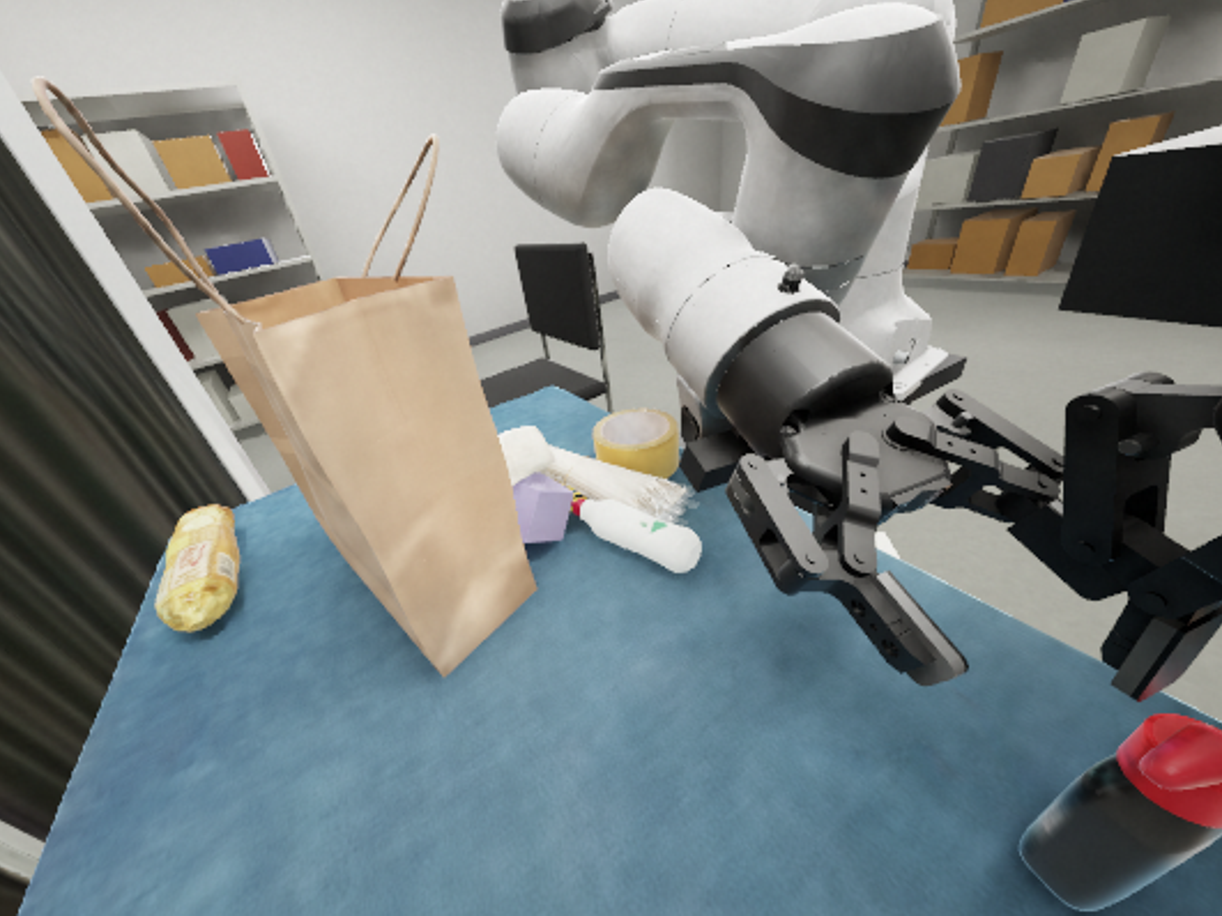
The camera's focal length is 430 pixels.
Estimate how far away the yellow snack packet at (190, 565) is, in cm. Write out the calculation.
Real size ≈ 7.3 cm
Edge pixels: (165, 560), (236, 576)
Apparent size = √((236 - 165)² + (576 - 560)²) = 73 px
Depth = focal length · real size / apparent size = 430 · 7.3 / 73 = 43.0 cm
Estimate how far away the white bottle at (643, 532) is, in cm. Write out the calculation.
Real size ≈ 11.9 cm
Edge pixels: (582, 504), (699, 558)
Apparent size = √((699 - 582)² + (558 - 504)²) = 129 px
Depth = focal length · real size / apparent size = 430 · 11.9 / 129 = 39.7 cm
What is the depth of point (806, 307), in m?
0.228
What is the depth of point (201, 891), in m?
0.240
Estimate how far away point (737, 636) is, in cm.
31.3
